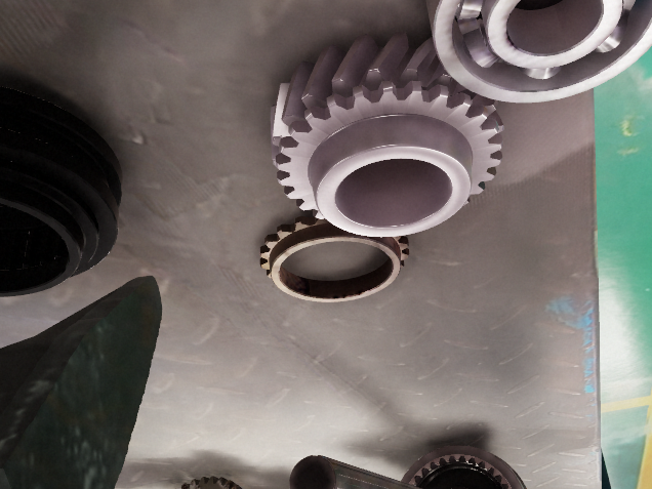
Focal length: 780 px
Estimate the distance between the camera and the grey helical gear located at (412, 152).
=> I'd estimate 180 millimetres.
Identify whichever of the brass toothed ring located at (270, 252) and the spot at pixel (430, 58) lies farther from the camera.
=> My answer is the brass toothed ring located at (270, 252).
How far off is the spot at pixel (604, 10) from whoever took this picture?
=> The depth is 161 millimetres.
